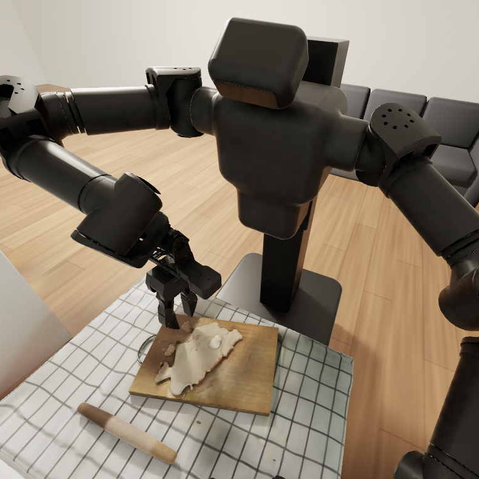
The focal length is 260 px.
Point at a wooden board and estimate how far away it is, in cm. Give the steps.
Location: (247, 389)
Endpoints: (198, 405), (212, 318)
Apparent size = sqrt((212 - 198)^2 + (405 - 318)^2) = 88 px
Physical size: about 19.8 cm
Distance = focal length * physical size / apparent size = 260 * 19.8 / 88 = 58.5 cm
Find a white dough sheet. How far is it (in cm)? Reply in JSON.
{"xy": [197, 360], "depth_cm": 59.9}
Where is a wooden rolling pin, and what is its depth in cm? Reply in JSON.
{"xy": [119, 424], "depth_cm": 49.5}
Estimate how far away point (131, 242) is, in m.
0.403
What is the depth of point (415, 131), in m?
0.424
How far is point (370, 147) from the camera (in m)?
0.473
